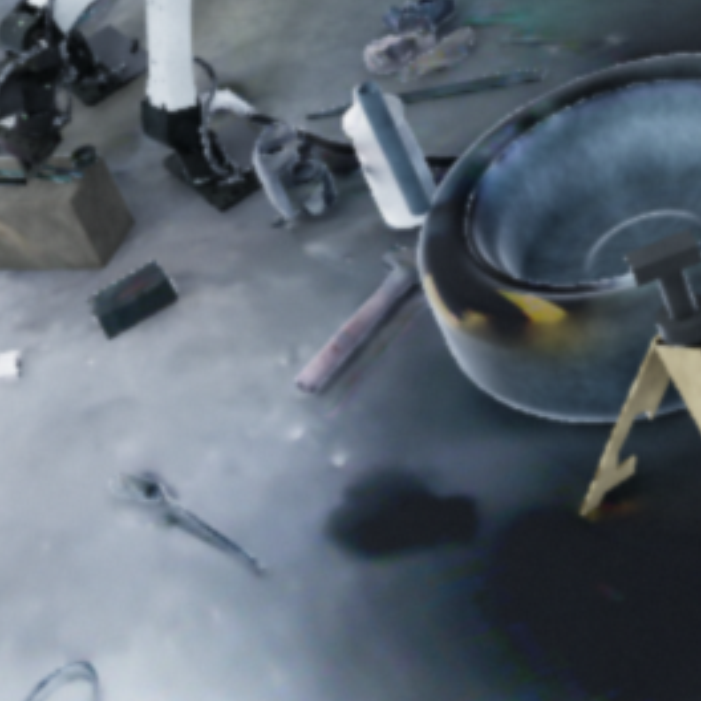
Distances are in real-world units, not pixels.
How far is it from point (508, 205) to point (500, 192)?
0.021 metres

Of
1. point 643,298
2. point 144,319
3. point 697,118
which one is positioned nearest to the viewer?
point 643,298

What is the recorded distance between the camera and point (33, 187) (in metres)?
4.841

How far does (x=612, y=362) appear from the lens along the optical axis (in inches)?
160.75

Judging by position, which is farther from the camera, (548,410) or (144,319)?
(144,319)

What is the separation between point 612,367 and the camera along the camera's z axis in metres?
4.089

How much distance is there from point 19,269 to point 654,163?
1025mm

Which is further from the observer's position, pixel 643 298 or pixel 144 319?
pixel 144 319

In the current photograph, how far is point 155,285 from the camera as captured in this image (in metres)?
4.699

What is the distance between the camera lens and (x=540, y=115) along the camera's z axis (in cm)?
443.3

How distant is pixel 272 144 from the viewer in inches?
186.17

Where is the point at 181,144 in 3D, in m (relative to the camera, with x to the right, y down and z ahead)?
(-0.244, -0.298, 4.833)

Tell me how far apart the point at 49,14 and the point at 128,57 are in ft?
2.197

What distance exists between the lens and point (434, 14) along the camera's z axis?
501.2 centimetres

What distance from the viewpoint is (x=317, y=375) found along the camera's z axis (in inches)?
174.47

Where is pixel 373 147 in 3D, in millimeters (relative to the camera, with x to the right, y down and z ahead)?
(31, -277, 4566)

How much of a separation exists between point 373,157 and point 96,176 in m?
0.474
